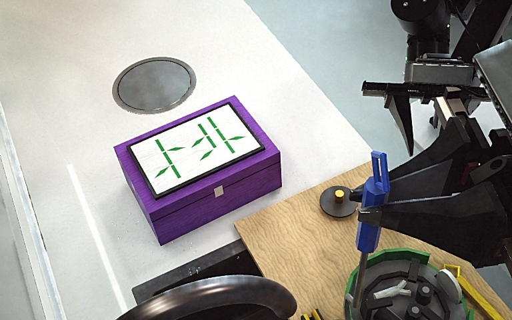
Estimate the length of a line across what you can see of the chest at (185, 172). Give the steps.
Actual size ≈ 23.1 cm
Endpoints: (135, 197), (265, 133)
Size in pixels = √((265 - 135)² + (197 - 133)²) = 145 px
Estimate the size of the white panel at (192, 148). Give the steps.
Actual size ≈ 18.9 cm
Endpoints: (140, 173), (246, 124)
Size in pixels = √((246 - 140)² + (173 - 124)²) = 117 px
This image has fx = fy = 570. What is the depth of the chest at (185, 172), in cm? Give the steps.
Depth = focal length · actual size / size in pixels = 570 · 23.1 / 145 = 90.8 cm
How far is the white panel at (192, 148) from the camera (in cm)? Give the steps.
Depth = focal length · actual size / size in pixels = 570 · 18.9 / 117 = 92.1 cm
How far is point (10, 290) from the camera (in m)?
0.645
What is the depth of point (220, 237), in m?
0.911
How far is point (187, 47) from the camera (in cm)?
122.7
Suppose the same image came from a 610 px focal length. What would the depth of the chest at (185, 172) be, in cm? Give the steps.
Depth = focal length · actual size / size in pixels = 610 · 23.1 / 145 = 97.2 cm
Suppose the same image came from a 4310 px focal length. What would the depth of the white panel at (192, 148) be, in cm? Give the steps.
Depth = focal length · actual size / size in pixels = 4310 · 18.9 / 117 = 696.2 cm
